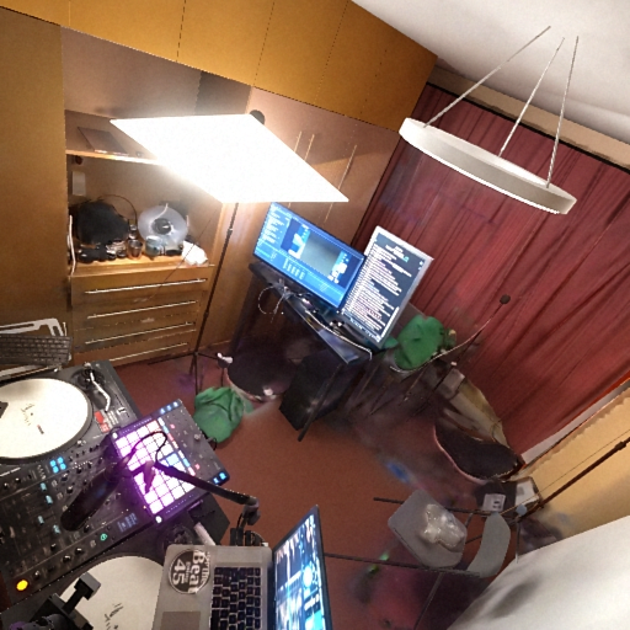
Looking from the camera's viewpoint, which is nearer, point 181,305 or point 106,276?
point 106,276

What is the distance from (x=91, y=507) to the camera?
71.6 centimetres

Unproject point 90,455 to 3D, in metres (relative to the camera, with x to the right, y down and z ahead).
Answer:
(-0.691, 0.433, 1.157)

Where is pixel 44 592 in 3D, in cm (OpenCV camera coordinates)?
(-64.0, 65.8, 89.3)

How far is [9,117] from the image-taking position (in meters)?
1.405

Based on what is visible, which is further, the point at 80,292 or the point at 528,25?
the point at 80,292

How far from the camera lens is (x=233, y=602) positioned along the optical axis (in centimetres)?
83.3

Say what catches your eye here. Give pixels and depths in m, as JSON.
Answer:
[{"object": "drawer", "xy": [100, 315], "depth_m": 2.180}, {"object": "white record", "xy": [57, 411], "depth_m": 1.230}, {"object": "green cloth", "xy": [215, 406], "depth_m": 2.476}, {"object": "dark turntable", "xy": [95, 389], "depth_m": 1.360}]

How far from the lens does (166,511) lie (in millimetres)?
1054

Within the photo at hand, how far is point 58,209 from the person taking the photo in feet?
5.607

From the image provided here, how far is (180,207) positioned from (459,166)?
210.7 cm

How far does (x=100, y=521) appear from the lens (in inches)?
40.83

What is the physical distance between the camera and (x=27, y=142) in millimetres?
1485

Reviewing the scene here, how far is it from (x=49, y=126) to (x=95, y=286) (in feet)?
2.709

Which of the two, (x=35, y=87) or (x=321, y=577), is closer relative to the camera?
(x=321, y=577)

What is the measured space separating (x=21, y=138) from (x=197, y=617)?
5.691ft

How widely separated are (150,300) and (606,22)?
7.669ft

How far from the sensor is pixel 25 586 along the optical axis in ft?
2.903
